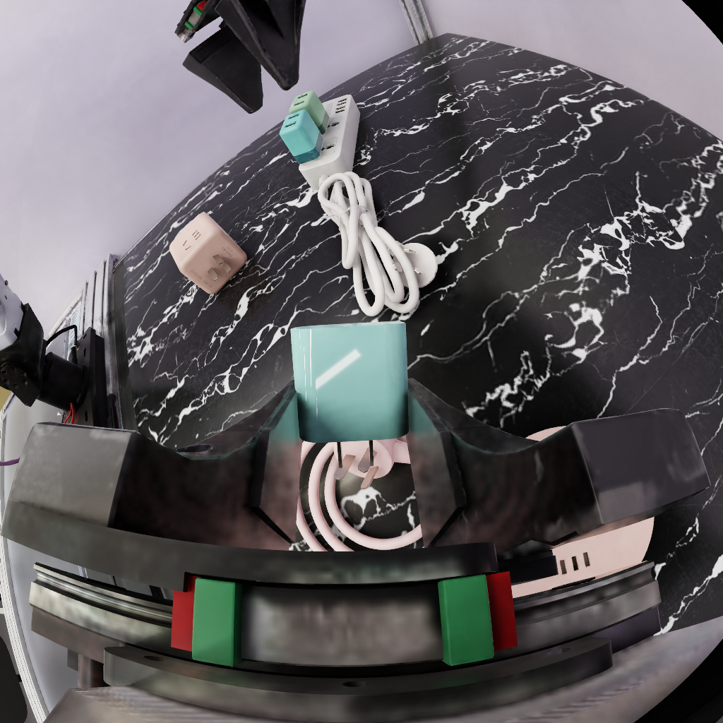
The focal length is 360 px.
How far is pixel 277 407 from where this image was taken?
0.362 ft

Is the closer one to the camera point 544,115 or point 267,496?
point 267,496

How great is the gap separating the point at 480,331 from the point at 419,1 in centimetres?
64.8

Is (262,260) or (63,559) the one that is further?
(262,260)

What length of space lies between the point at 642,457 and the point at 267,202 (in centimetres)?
43.4

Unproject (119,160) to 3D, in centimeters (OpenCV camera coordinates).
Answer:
(-40.4, -33.6, 44.8)

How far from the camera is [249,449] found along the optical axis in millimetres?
79

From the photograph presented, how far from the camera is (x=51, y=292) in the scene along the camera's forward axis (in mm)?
529

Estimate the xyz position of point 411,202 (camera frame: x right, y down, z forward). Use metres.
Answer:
(0.046, -0.143, 0.306)

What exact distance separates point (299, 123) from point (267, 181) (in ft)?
0.421

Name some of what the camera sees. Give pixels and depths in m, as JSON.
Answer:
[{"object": "coiled white cable", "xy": [411, 267], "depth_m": 0.237}, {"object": "teal usb charger", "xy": [372, 371], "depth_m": 0.127}, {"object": "light blue block", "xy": [301, 142], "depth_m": 0.314}]

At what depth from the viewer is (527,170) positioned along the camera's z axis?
10.78 inches

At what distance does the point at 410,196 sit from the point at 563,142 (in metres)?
0.168

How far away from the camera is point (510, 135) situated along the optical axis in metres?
0.297

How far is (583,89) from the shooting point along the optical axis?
11.42 inches

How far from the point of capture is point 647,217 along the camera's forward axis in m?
0.215

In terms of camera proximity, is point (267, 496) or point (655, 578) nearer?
point (267, 496)

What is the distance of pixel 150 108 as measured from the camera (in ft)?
1.354
